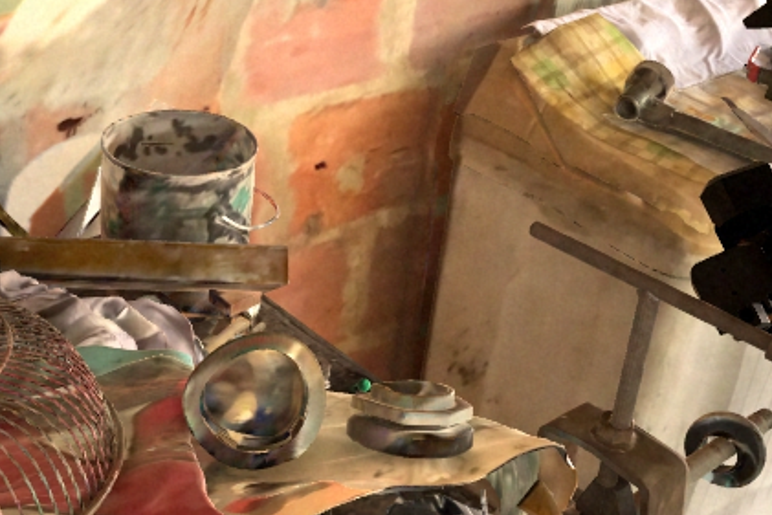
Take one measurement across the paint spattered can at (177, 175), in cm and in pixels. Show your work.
True size ≈ 15.4 cm
Endpoints: (101, 174), (254, 178)
Size in pixels = √((254 - 101)² + (178 - 174)²) = 153 px
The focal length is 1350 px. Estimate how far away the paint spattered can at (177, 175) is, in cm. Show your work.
Depth = focal length × true size / size in pixels = 1350 × 15.4 / 153 = 135.9 cm
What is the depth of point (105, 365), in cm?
90.0
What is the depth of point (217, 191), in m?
1.325
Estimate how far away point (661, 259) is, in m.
1.566
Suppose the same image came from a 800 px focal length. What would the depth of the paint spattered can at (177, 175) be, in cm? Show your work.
Depth = focal length × true size / size in pixels = 800 × 15.4 / 153 = 80.5 cm
